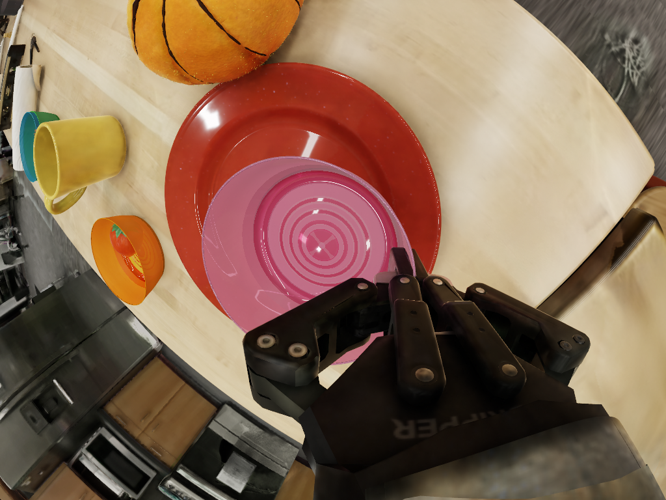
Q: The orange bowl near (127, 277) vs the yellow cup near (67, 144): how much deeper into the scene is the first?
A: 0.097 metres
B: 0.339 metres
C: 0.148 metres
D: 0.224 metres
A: C
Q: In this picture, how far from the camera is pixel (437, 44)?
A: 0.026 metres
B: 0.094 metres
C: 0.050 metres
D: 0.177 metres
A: D
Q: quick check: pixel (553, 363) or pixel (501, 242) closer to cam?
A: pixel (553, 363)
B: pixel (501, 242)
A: A
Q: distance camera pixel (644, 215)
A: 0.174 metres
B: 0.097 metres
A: A
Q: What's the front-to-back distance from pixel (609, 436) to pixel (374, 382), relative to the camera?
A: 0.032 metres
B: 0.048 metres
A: B
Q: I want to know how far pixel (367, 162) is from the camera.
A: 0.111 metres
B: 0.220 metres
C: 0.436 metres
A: B
